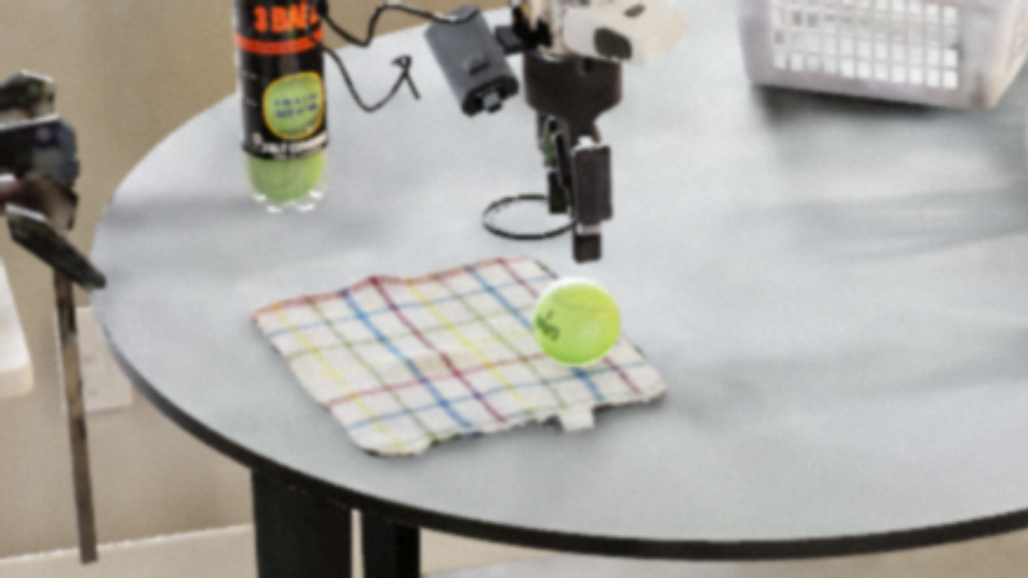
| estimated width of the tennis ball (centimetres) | 7 |
